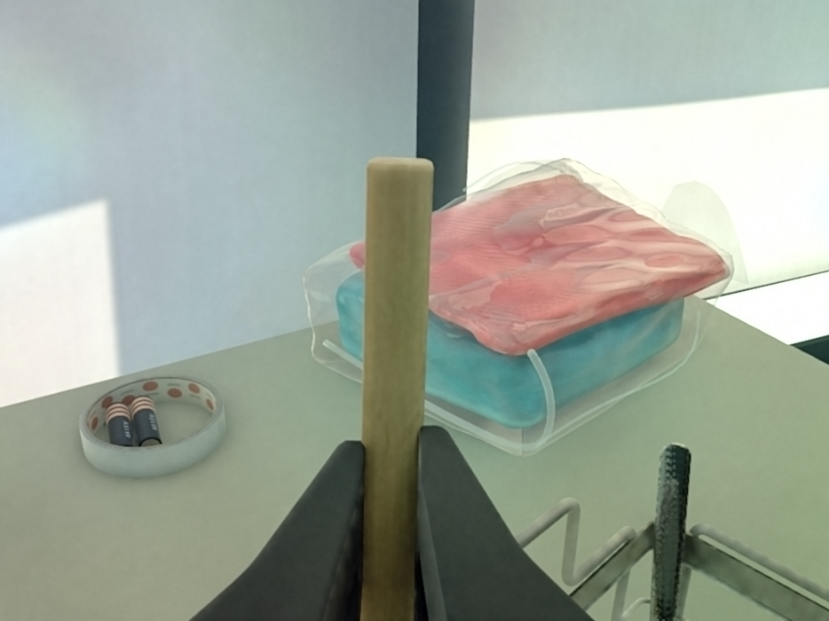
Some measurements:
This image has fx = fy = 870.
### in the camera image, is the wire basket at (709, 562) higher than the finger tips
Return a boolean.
False

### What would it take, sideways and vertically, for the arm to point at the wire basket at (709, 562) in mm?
right by 89, then down by 131

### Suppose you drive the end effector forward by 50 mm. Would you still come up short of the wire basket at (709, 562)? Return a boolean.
True

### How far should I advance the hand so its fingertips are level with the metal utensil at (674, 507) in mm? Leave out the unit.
111

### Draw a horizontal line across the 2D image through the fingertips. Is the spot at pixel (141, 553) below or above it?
Below

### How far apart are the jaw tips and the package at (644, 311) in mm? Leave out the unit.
447

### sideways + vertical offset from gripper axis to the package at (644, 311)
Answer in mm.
right by 138, then down by 212

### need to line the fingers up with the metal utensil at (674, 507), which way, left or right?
right

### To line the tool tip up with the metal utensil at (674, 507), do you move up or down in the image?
down

